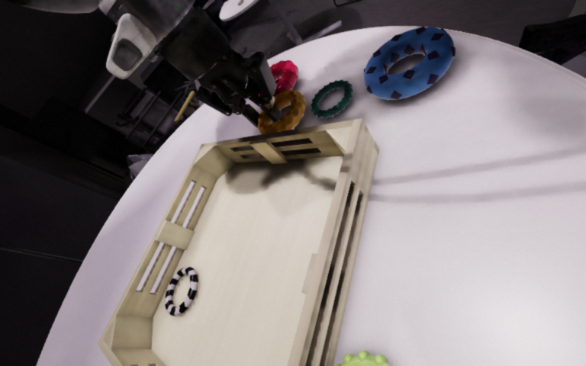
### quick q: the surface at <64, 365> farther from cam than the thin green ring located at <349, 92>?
yes

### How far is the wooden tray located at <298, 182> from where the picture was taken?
~31.5cm

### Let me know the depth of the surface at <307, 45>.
~48.0cm

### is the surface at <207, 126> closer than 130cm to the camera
yes

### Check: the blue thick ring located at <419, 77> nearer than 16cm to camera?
no

